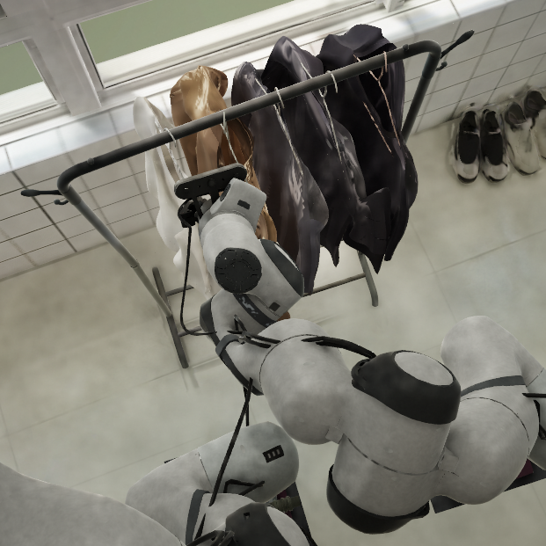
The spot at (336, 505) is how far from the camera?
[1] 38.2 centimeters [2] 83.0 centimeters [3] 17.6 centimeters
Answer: [2]
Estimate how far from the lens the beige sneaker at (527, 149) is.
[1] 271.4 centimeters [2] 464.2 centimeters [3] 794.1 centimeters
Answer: [1]
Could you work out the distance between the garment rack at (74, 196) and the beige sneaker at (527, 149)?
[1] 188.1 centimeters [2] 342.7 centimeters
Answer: [1]
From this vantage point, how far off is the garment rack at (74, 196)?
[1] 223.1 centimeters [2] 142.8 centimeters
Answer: [2]
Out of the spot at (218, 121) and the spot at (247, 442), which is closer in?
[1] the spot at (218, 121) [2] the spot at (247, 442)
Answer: [2]
